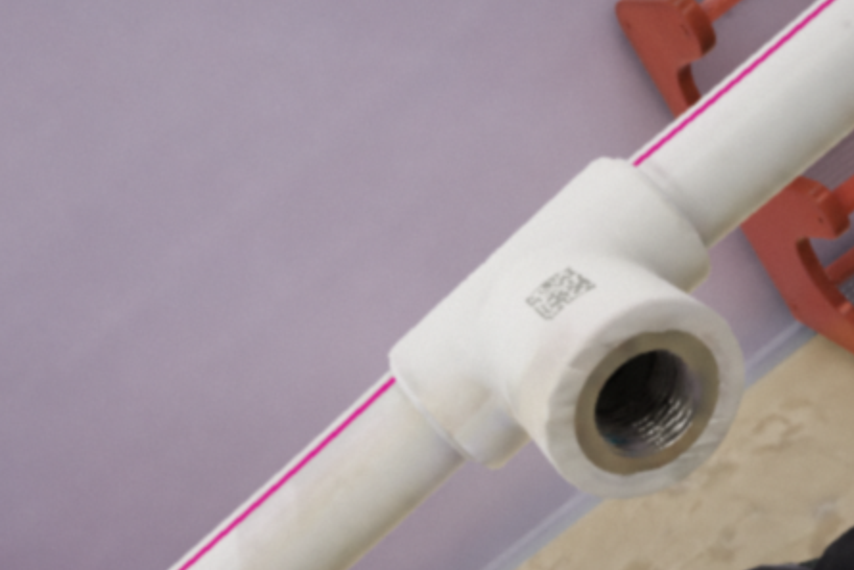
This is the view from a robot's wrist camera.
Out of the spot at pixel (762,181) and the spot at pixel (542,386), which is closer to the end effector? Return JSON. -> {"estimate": "spot at pixel (542,386)"}
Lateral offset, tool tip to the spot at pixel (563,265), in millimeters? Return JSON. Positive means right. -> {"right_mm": 30}
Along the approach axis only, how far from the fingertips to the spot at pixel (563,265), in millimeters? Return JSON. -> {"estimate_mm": 72}
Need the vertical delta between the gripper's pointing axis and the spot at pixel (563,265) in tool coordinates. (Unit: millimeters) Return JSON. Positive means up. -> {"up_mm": 13}
